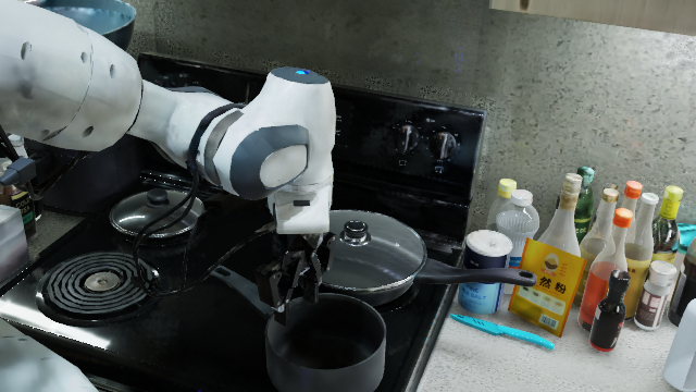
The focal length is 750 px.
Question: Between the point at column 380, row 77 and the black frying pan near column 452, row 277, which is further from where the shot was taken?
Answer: the point at column 380, row 77

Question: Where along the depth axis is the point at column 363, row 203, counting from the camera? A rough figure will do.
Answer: 158 cm

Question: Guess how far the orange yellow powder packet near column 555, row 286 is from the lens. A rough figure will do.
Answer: 137 cm

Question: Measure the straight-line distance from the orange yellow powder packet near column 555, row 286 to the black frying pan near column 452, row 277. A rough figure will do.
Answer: 20 cm

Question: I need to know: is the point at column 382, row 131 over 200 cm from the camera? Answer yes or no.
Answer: no

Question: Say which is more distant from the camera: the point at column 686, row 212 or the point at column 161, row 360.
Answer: the point at column 686, row 212

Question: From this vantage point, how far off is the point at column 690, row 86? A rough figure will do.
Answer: 138 cm

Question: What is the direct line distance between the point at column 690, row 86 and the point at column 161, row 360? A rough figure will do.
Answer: 105 cm

